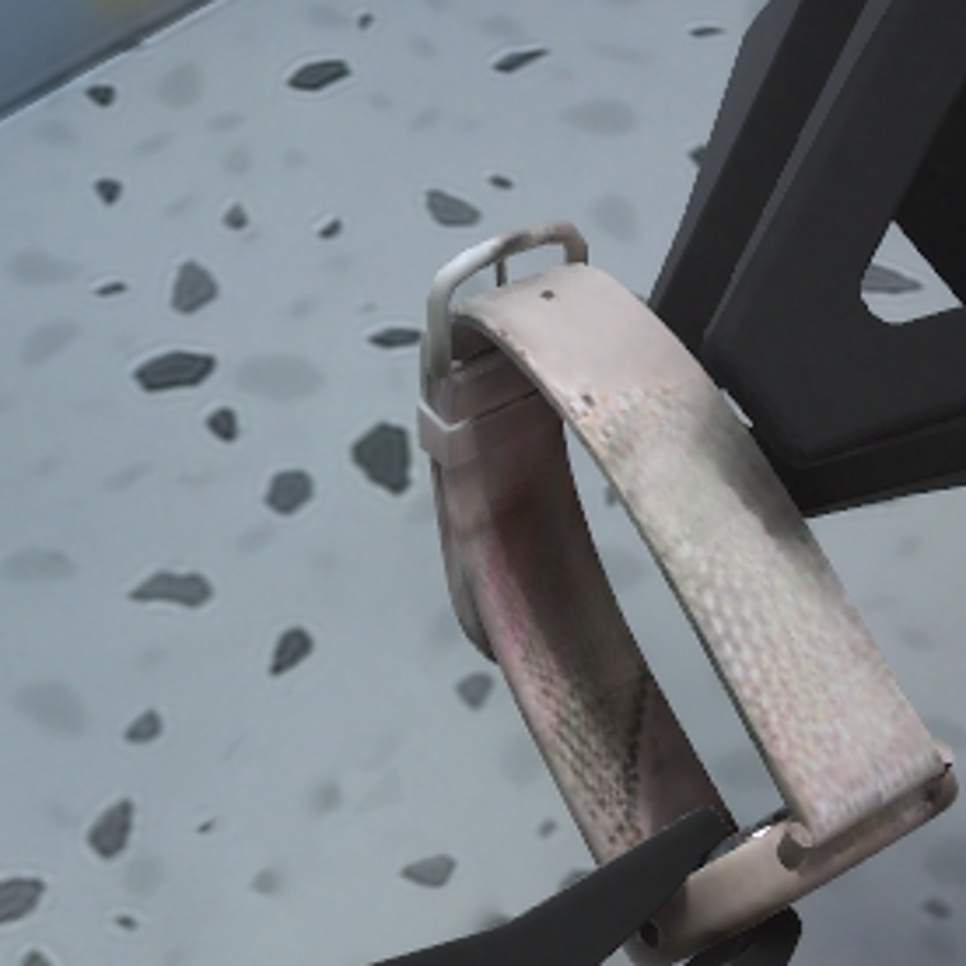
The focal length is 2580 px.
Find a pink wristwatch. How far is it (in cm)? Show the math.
Location: (743, 530)
Edge pixels: (446, 266), (811, 892)
Span in the image = √((811 − 446)² + (892 − 266)²) = 725 px
Actual span ≈ 7.0 cm
Distance from the camera = focal length × actual span ÷ span in the image = 2580 × 7.0 ÷ 725 = 24.9 cm
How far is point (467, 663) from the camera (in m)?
0.574
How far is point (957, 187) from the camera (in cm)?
28.8
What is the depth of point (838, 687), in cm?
24.4
